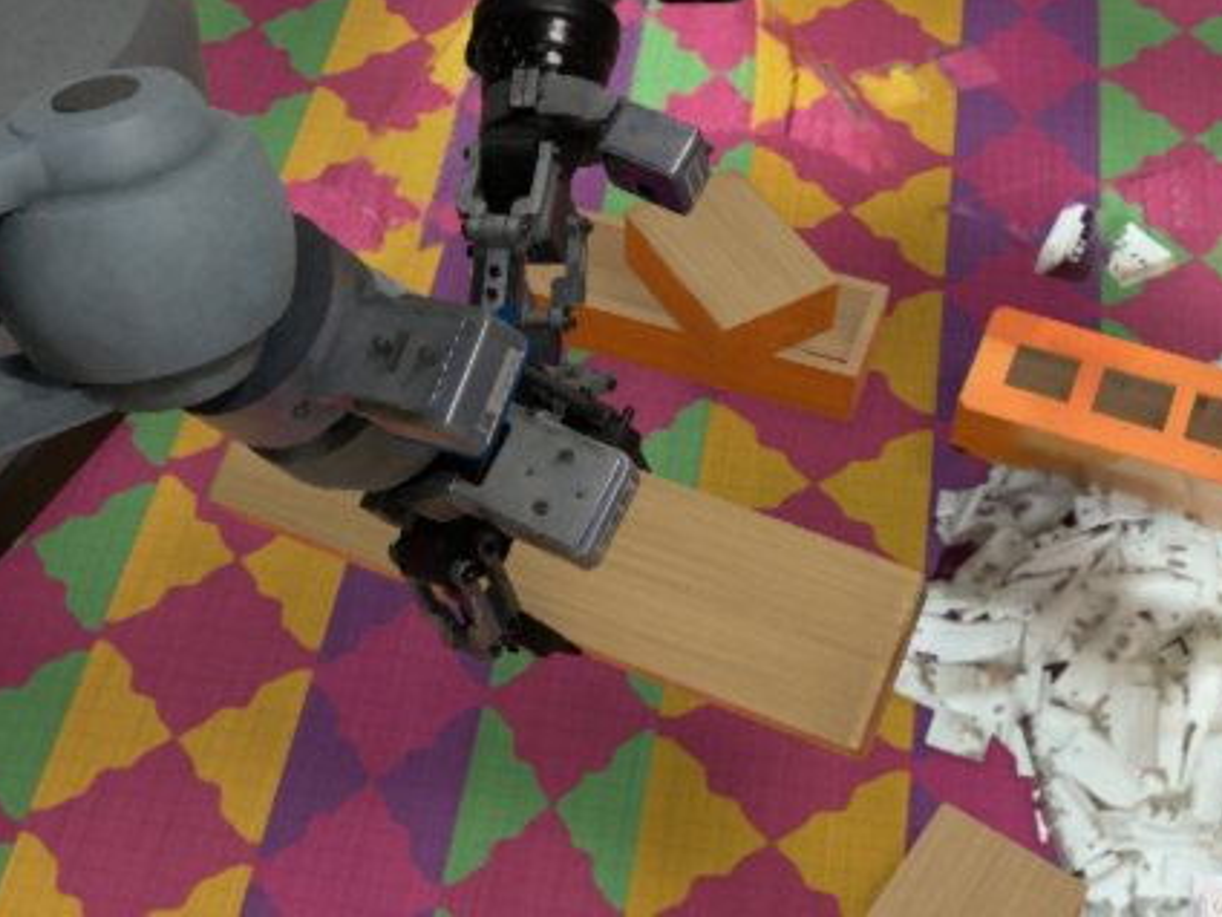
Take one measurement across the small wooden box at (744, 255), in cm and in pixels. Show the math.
True size ≈ 8.6 cm
Opposite edges: (671, 317), (785, 222)
Size in the image = √((785 - 671)² + (317 - 222)²) = 148 px
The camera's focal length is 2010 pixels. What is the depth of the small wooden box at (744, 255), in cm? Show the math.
Depth = focal length · true size / size in the image = 2010 · 8.6 / 148 = 116.8 cm
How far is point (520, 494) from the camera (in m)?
0.70
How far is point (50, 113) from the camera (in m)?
0.59
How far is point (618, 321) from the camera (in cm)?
117.2
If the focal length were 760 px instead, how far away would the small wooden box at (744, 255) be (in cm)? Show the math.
Depth = focal length · true size / size in the image = 760 · 8.6 / 148 = 44.2 cm
